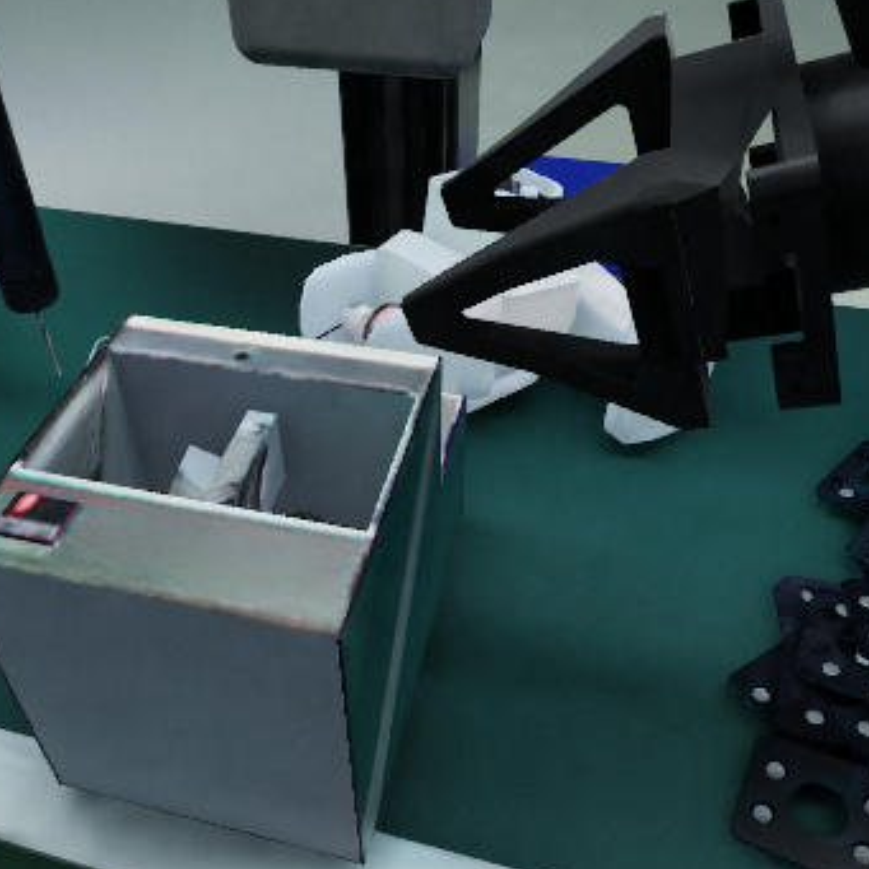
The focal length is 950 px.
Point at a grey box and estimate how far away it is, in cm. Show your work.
Position in the image: (154, 467)
Endpoints: (128, 802), (254, 331)
Size in the image = √((254 - 128)² + (802 - 331)²) = 488 px
True size ≈ 18.7 cm
Distance = focal length · true size / size in the image = 950 · 18.7 / 488 = 36.4 cm
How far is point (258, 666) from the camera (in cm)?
28.0
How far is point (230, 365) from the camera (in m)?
0.35
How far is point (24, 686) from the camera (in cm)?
33.2
